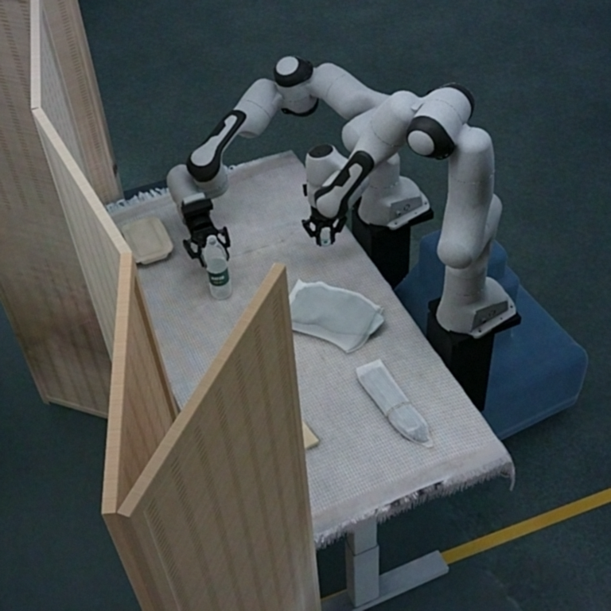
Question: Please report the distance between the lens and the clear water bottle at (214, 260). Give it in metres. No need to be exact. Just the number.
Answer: 2.7

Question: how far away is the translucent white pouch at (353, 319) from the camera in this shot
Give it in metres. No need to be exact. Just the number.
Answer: 2.7

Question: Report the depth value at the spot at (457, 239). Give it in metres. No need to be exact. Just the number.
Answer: 2.4

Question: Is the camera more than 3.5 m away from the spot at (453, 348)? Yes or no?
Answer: No

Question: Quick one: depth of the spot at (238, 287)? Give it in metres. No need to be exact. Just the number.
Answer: 2.9

